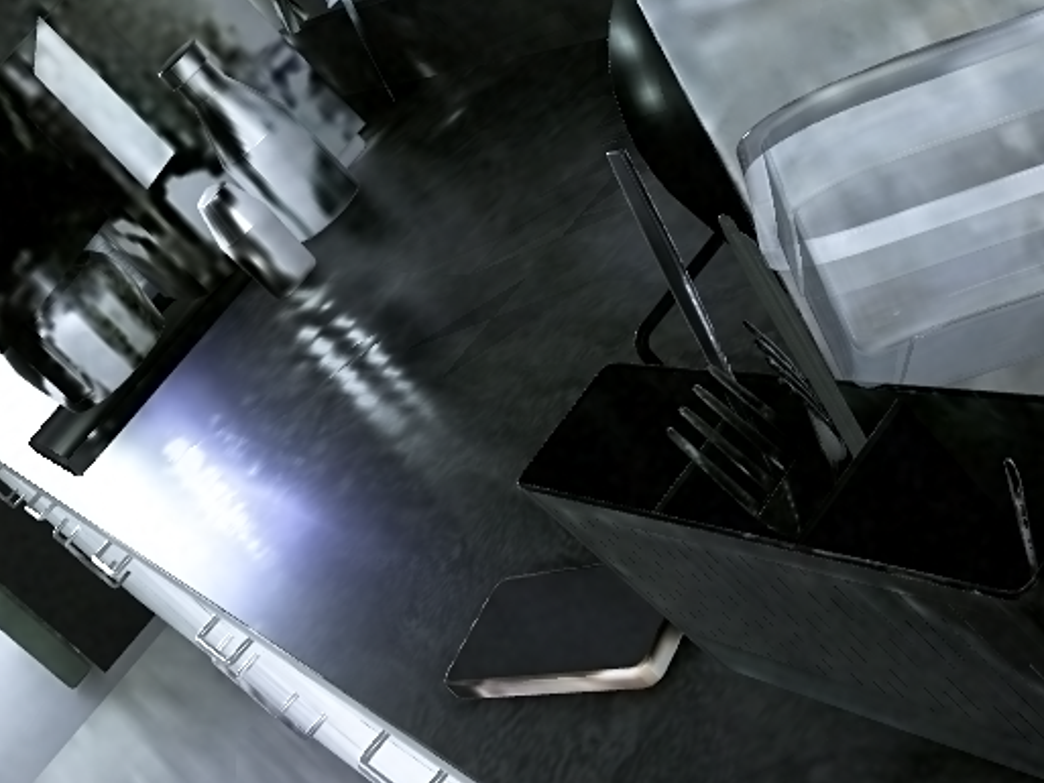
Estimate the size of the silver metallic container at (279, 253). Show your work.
Real span: about 12.6 cm
Edges: (206, 189), (302, 284)
Span in pixels = sqrt((302 - 206)^2 + (284 - 189)^2) = 135 px
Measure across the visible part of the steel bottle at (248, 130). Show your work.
Real span: about 22.4 cm
Edges: (172, 54), (335, 217)
Span in pixels = sqrt((335 - 172)^2 + (217 - 54)^2) = 231 px
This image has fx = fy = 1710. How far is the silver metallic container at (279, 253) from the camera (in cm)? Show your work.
Depth = focal length * real span / span in pixels = 1710 * 12.6 / 135 = 159.6 cm
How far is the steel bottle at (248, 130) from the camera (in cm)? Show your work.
Depth = focal length * real span / span in pixels = 1710 * 22.4 / 231 = 165.8 cm
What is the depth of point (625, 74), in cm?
63.4
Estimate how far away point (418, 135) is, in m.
1.71
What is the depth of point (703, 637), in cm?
63.1
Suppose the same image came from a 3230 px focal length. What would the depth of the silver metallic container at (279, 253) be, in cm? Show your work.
Depth = focal length * real span / span in pixels = 3230 * 12.6 / 135 = 301.5 cm
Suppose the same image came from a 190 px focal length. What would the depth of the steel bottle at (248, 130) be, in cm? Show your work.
Depth = focal length * real span / span in pixels = 190 * 22.4 / 231 = 18.4 cm
